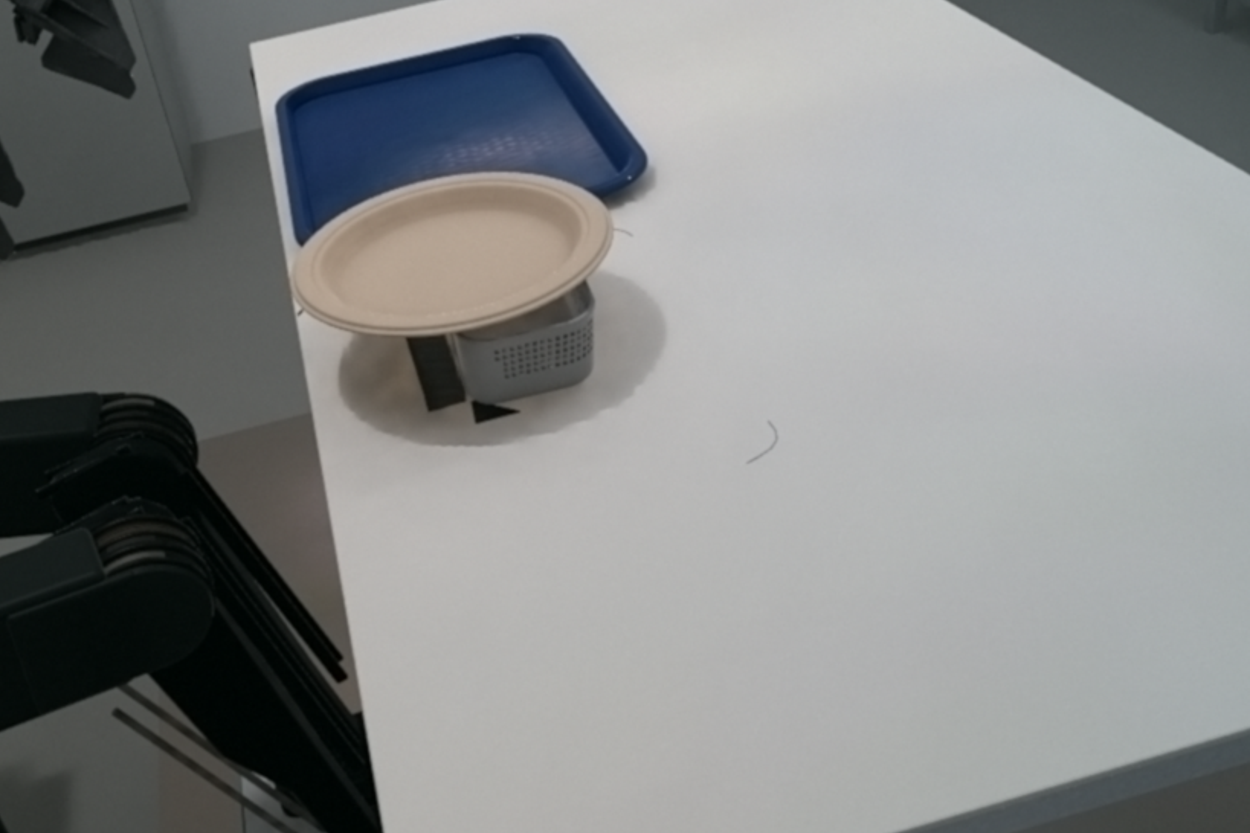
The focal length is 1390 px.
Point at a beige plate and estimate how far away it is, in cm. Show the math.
Pixel: (426, 252)
Opposite edges: (290, 286), (612, 222)
Span in the image = √((612 - 290)² + (286 - 222)²) = 328 px
Actual span ≈ 22.3 cm
Depth = focal length × actual span / span in the image = 1390 × 22.3 / 328 = 94.5 cm
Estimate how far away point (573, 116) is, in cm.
130.5
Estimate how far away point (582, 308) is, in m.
0.95
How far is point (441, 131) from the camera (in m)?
1.33
